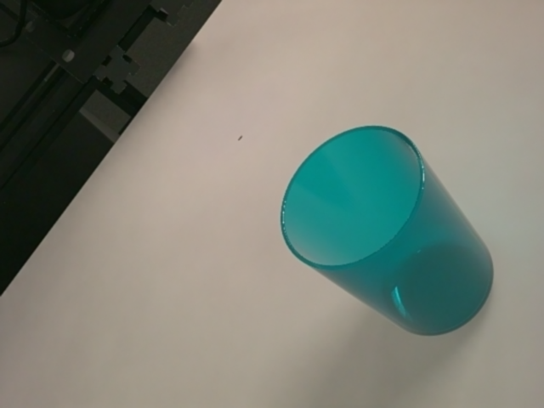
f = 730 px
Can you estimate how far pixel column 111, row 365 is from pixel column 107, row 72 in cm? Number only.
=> 23.6
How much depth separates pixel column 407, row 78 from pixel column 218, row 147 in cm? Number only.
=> 7.6
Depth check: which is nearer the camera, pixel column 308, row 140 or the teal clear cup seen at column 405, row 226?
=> teal clear cup seen at column 405, row 226
